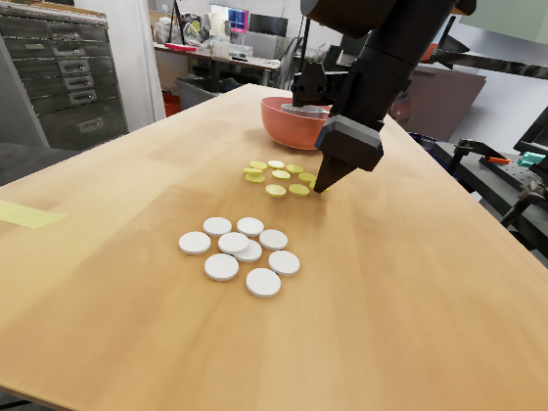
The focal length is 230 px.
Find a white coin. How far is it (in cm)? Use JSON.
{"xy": [241, 240], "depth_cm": 22.0}
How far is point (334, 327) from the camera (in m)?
0.173
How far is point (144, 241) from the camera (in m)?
0.213
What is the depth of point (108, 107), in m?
1.622
